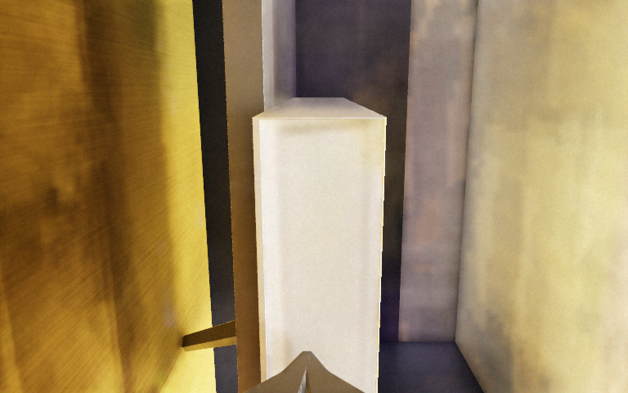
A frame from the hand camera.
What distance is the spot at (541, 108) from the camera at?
33.9 centimeters
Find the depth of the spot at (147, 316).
42.8 centimeters
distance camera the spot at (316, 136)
16.0 centimeters
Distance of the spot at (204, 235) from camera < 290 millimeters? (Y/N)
N
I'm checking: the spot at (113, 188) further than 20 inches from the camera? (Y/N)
N
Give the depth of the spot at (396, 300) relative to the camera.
53.8 centimeters
